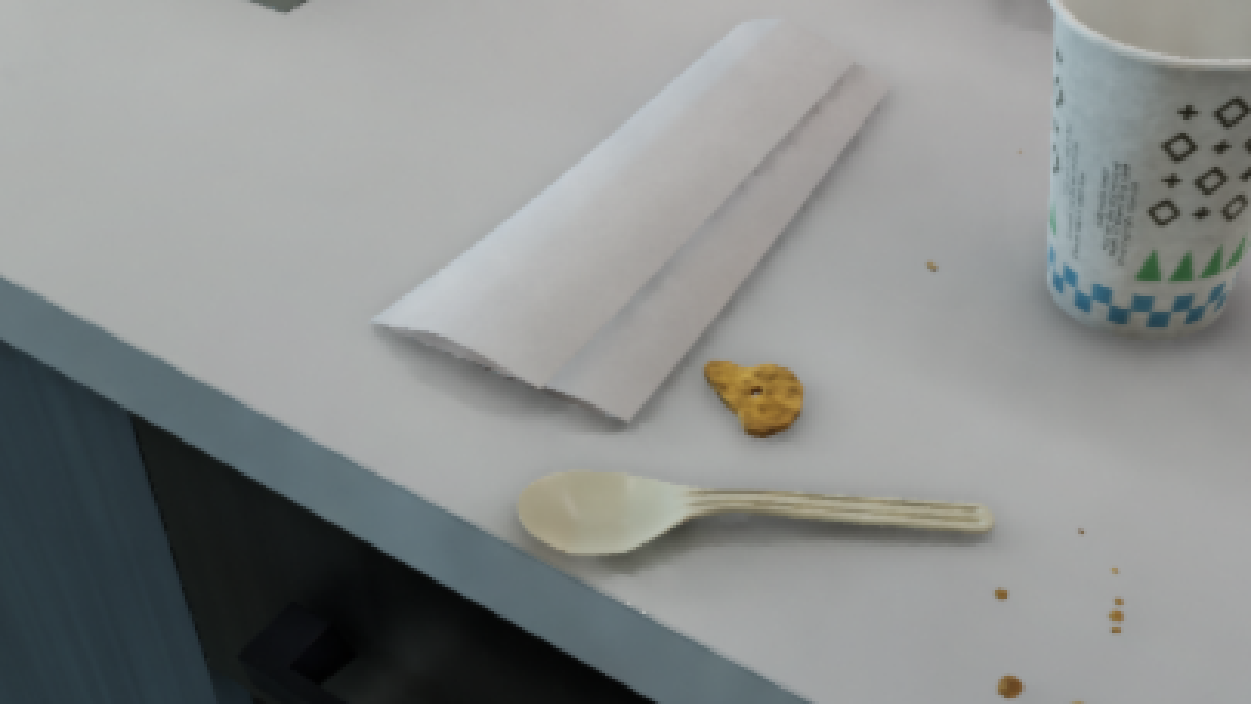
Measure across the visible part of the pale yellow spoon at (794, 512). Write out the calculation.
True span: about 14.4 cm
Opposite edges: (518, 512), (991, 512)
Span in pixels = 991 - 518 = 473 px
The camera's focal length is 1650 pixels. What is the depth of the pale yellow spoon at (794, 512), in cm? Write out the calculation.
Depth = focal length * true span / span in pixels = 1650 * 14.4 / 473 = 50.2 cm
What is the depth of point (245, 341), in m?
0.596
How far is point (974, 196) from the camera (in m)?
0.630
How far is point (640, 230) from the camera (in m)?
0.599
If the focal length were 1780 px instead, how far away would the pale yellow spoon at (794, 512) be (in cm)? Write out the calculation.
Depth = focal length * true span / span in pixels = 1780 * 14.4 / 473 = 54.2 cm
